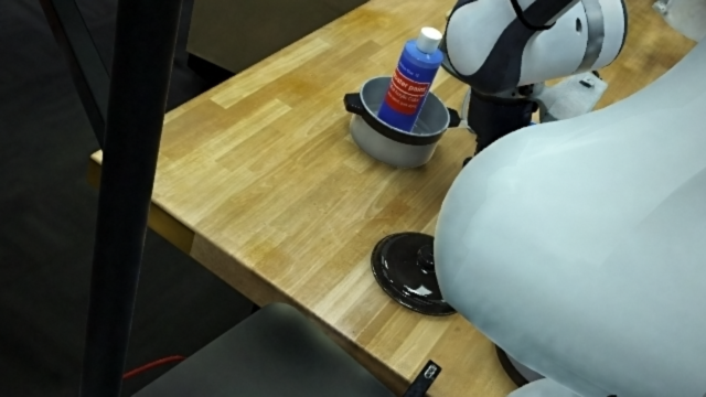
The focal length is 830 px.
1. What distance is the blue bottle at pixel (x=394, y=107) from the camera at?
The photo places the blue bottle at pixel (x=394, y=107) at a depth of 106.9 centimeters.
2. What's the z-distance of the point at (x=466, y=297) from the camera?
Looking through the camera, the point at (x=466, y=297) is about 36.2 centimeters away.
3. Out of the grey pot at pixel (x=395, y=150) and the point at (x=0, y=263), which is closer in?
When the grey pot at pixel (x=395, y=150) and the point at (x=0, y=263) are compared by distance to the camera, the closer is the grey pot at pixel (x=395, y=150).
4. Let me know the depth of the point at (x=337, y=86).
The distance from the camera to the point at (x=337, y=86) is 117.9 centimeters.
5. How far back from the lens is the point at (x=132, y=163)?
The point at (x=132, y=163) is at a depth of 42.1 centimeters.
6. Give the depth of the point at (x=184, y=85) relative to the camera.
The range from the camera to the point at (x=184, y=85) is 234.9 centimeters.
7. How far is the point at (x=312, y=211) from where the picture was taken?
Along the camera's viewing axis, the point at (x=312, y=211) is 97.2 centimeters out.
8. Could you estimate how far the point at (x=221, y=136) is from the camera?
The distance from the camera to the point at (x=221, y=136) is 102.3 centimeters.
